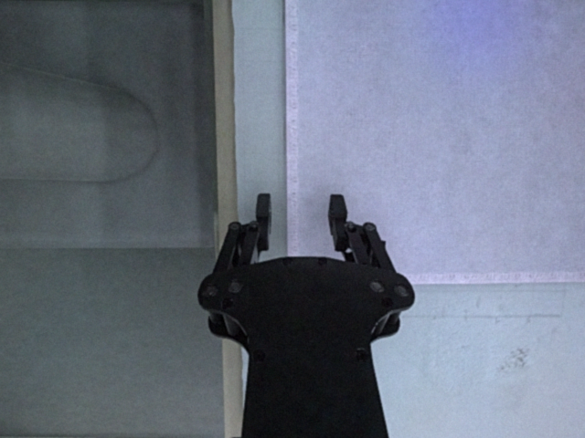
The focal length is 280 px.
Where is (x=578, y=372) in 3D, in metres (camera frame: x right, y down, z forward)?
(0.221, 0.119, 0.216)

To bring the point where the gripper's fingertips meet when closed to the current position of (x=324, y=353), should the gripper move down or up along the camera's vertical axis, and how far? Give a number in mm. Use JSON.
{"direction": "down", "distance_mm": 53}

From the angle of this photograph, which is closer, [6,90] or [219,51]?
[219,51]

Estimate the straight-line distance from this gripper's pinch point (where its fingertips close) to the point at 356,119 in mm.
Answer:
72

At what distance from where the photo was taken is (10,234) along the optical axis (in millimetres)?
558

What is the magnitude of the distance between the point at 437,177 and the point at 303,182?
0.303 feet

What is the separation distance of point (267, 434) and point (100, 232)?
612 mm

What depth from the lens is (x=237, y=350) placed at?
0.751 ft

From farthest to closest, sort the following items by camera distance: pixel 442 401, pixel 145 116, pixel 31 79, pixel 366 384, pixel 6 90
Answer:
pixel 145 116 → pixel 31 79 → pixel 6 90 → pixel 442 401 → pixel 366 384

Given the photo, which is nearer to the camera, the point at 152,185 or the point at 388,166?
the point at 388,166

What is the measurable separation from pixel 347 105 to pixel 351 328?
141 mm

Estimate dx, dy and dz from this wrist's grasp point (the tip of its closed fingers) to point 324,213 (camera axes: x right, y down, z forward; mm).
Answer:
(17, 3, 19)

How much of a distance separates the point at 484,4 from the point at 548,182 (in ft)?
0.413

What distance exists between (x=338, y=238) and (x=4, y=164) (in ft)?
1.685

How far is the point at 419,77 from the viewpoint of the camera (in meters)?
0.183

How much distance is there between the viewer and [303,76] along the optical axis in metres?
0.181

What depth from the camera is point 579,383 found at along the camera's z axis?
217mm

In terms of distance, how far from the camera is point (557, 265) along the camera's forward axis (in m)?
0.202

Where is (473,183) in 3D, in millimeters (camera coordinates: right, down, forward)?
(125, -24, 193)

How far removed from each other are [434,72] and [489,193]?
0.297 ft

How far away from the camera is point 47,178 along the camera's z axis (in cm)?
46.9

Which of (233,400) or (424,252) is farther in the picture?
(233,400)

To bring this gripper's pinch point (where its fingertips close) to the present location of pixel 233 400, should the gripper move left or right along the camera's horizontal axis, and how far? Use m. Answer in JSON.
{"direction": "left", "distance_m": 0.054}

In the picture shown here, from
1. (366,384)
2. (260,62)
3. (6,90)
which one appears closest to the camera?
(366,384)

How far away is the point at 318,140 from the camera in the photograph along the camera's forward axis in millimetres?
187

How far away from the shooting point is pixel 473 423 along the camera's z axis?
0.220 meters

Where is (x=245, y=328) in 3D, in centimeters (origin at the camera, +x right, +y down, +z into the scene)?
(-1.7, 4.1, 10.4)
